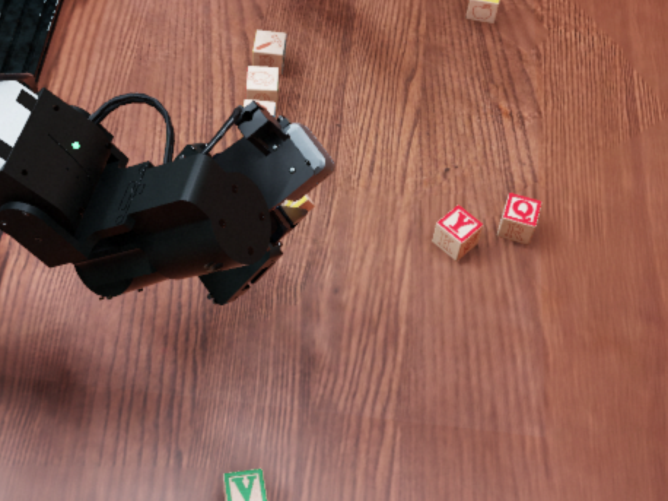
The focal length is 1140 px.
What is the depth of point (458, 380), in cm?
94.0
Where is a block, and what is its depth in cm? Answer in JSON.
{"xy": [457, 240], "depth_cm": 98.5}
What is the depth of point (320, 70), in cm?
113.4
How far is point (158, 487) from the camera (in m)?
0.876
